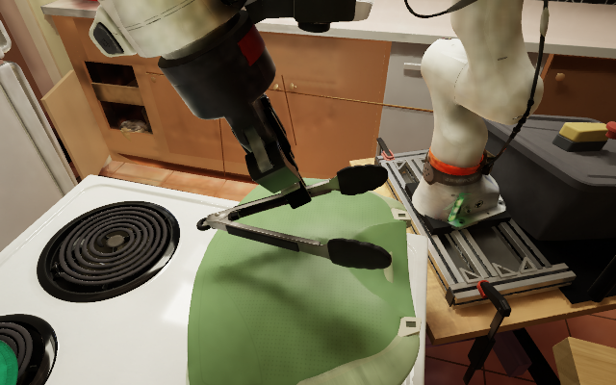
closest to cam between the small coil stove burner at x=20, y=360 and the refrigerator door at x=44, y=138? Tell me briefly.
It's the small coil stove burner.

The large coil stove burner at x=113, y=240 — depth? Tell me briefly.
The large coil stove burner at x=113, y=240 sits about 0.705 m away.

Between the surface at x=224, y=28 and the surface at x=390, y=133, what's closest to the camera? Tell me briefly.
The nearer one is the surface at x=224, y=28.

